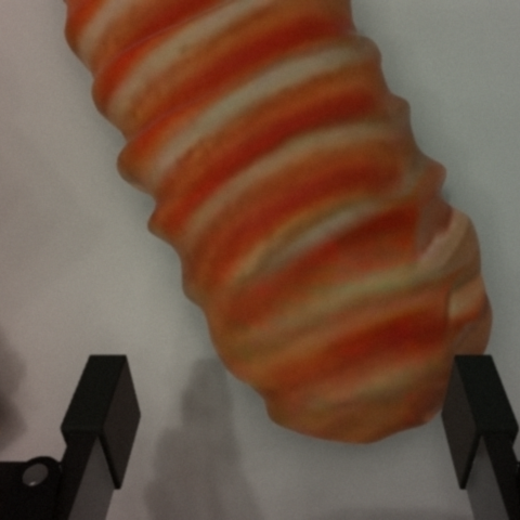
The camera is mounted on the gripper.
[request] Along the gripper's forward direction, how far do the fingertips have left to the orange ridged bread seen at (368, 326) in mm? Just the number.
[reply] 10
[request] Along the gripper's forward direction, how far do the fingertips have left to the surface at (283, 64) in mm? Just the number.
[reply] 48
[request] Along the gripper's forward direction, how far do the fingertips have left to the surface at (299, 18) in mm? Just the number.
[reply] 59
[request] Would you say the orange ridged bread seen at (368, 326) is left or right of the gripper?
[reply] right
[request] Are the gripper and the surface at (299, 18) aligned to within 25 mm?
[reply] No
